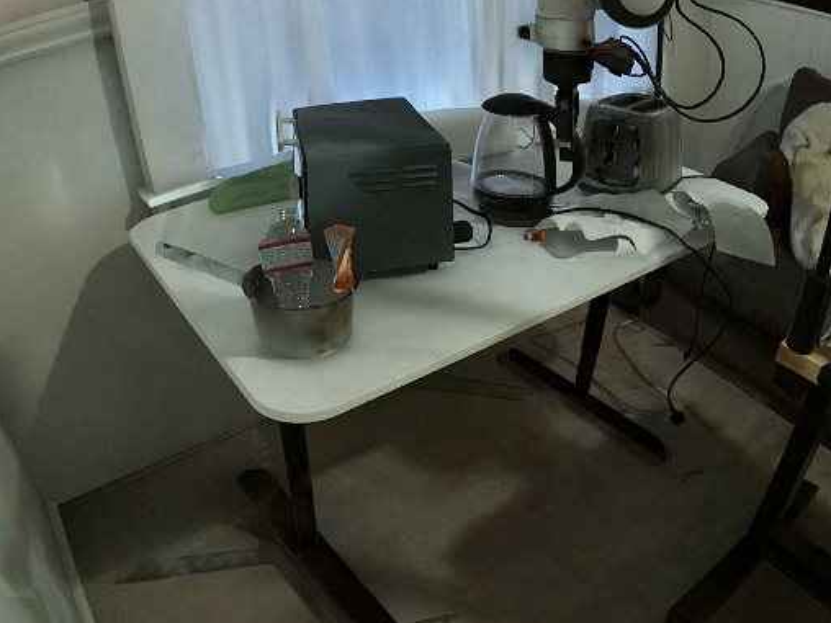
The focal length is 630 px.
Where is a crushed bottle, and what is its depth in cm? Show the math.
Position in the image: (290, 280)
Edge pixels: (260, 261), (312, 256)
Apparent size = sqrt((312 - 260)^2 + (261 - 256)^2) = 52 px
Physical size: about 6.8 cm
Depth = focal length * physical size / apparent size = 630 * 6.8 / 52 = 82.4 cm
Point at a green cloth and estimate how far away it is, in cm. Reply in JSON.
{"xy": [244, 188], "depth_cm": 125.1}
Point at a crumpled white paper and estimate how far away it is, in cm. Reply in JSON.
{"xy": [597, 228], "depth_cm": 93.2}
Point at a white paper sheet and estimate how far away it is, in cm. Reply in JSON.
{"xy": [753, 236], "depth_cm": 98.4}
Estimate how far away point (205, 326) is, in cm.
89.7
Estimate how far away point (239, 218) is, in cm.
121.5
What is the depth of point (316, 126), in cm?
96.2
